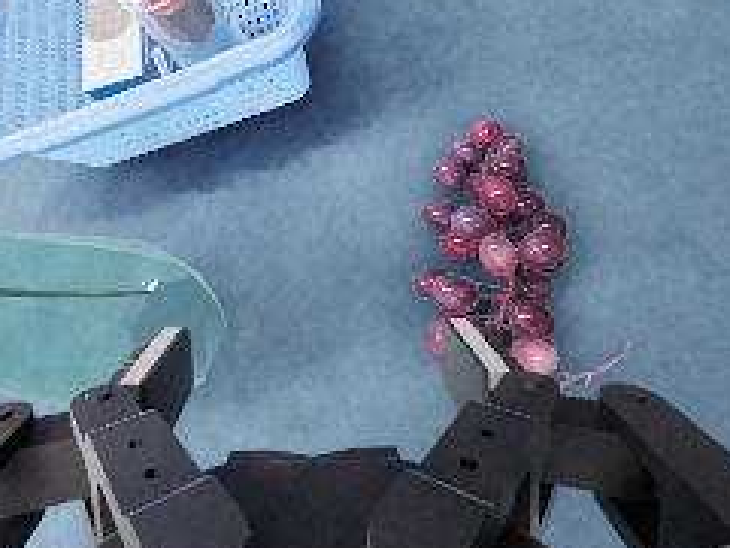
1. Compute the depth of the clear plastic jar at (159, 4) in camera coordinates.
I'd estimate 0.247 metres.
2. Determine the distance from the red grapes at (540, 222) to the surface at (637, 437).
I get 0.181 metres.
3. Tell me how far into the scene the red grapes at (540, 222) sits, measured from the camera.
0.261 metres.
4. distance camera the surface at (334, 286)
Close to 0.307 metres.
5. Say which is nearer to the lens: the surface at (649, 428) or the surface at (543, 101).
Looks like the surface at (649, 428).
6. Which object lies further away from the lens, the surface at (386, 10) or the surface at (404, 501)?
That would be the surface at (386, 10).
